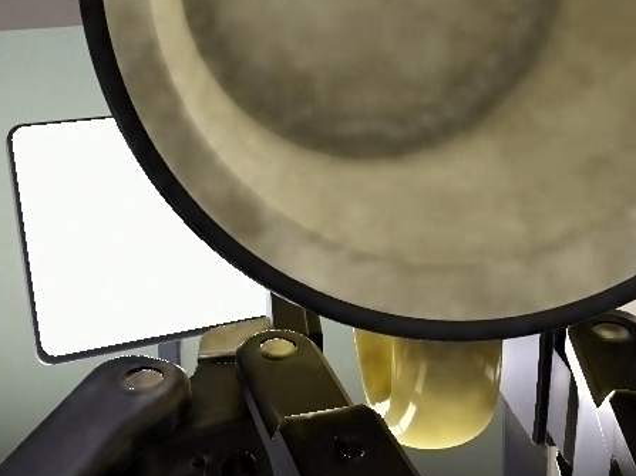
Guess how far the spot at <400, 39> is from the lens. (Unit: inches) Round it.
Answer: about 7 in
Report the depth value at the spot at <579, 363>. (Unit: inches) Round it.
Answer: about 5 in
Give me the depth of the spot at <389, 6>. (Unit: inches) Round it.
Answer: about 7 in
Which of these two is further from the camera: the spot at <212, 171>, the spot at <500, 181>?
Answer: the spot at <500, 181>
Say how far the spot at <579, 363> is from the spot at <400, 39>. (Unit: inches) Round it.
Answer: about 3 in
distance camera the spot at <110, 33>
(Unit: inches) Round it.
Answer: about 4 in
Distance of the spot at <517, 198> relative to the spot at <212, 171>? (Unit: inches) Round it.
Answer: about 2 in
